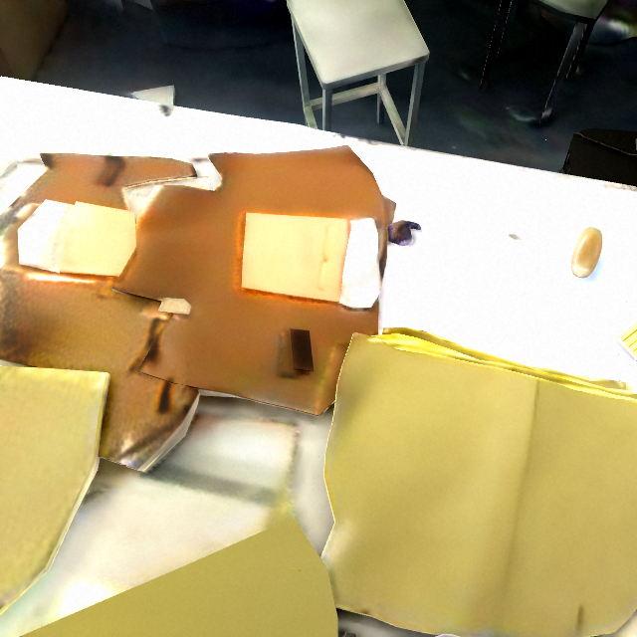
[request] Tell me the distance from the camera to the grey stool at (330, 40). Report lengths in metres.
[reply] 1.98 m
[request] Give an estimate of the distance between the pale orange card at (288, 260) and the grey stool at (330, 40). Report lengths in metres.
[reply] 0.85 m
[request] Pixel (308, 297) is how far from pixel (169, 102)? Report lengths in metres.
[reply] 1.52 m
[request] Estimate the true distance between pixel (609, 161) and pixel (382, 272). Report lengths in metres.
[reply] 1.06 m
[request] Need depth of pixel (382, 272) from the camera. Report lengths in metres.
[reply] 1.43 m
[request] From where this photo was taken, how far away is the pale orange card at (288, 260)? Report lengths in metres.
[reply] 1.43 m
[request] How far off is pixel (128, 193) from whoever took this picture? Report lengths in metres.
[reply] 1.52 m
